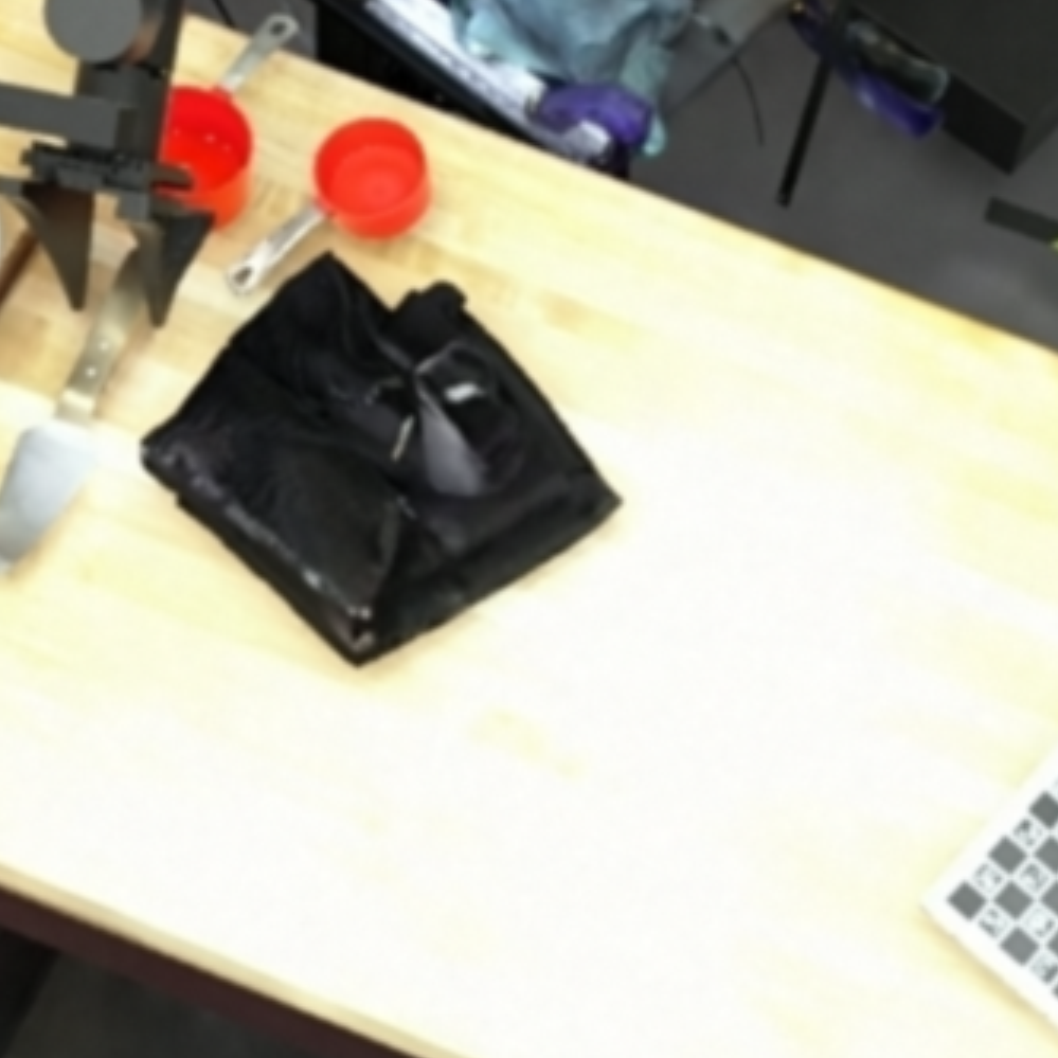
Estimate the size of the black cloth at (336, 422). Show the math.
Actual size ≈ 22.6 cm
Edge pixels: (251, 317), (481, 599)
Size in the image = sqrt((481 - 251)^2 + (599 - 317)^2) = 364 px
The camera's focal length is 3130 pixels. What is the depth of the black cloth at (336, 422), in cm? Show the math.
Depth = focal length * actual size / size in the image = 3130 * 22.6 / 364 = 194.3 cm
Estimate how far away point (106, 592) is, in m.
1.859
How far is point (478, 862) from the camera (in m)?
1.810
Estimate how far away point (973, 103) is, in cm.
313.1
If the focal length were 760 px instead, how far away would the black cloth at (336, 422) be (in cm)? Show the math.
Depth = focal length * actual size / size in the image = 760 * 22.6 / 364 = 47.2 cm
